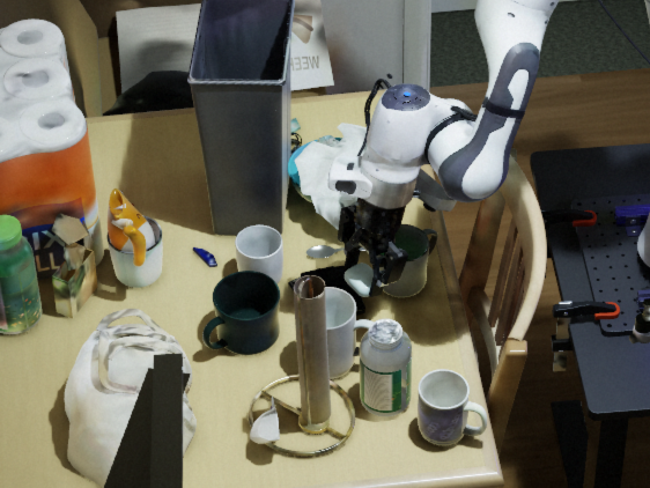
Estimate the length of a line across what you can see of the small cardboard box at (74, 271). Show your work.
True size ≈ 16.0 cm
Edges: (73, 217), (75, 315)
Apparent size = √((75 − 73)² + (315 − 217)²) = 98 px
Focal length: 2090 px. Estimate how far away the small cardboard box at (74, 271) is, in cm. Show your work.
Depth = focal length × true size / apparent size = 2090 × 16.0 / 98 = 341.2 cm
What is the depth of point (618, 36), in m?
5.074
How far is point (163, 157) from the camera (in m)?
3.625
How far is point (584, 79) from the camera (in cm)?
496.0
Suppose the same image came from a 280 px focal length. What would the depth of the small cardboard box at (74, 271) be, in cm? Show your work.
Depth = focal length × true size / apparent size = 280 × 16.0 / 98 = 45.7 cm
